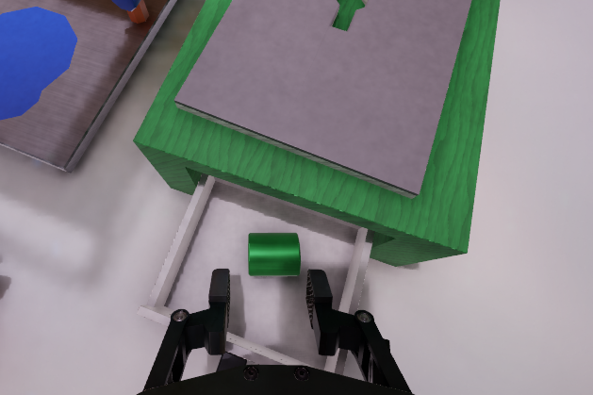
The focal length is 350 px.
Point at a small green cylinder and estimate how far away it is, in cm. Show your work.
Location: (272, 253)
Opposite edges: (248, 254), (300, 254)
Apparent size = 300 - 248 = 52 px
Physical size ~ 2.7 cm
Distance = focal length * physical size / apparent size = 350 * 2.7 / 52 = 18.2 cm
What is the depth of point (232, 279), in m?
0.194
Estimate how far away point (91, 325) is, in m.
0.197
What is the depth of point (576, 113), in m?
0.239
